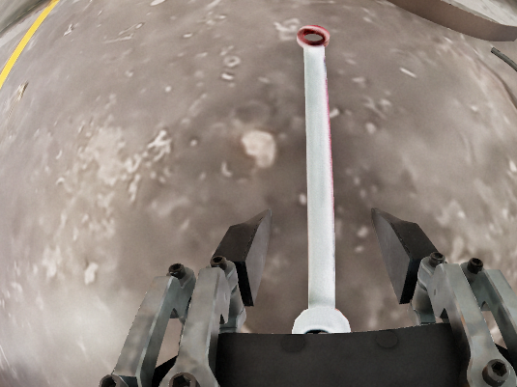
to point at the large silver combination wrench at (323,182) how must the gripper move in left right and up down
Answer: right 0.0 cm, up 1.5 cm
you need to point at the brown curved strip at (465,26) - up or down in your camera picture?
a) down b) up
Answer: b
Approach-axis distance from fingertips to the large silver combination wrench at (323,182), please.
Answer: 0.6 cm
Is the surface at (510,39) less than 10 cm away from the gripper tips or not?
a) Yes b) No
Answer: b
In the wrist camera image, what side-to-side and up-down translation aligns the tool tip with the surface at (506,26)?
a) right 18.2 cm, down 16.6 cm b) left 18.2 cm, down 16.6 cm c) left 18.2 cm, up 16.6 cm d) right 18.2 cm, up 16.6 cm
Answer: d
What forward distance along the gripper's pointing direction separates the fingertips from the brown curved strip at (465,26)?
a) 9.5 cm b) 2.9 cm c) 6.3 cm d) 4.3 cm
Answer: a
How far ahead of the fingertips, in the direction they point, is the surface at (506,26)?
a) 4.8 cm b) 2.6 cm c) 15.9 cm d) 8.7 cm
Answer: d
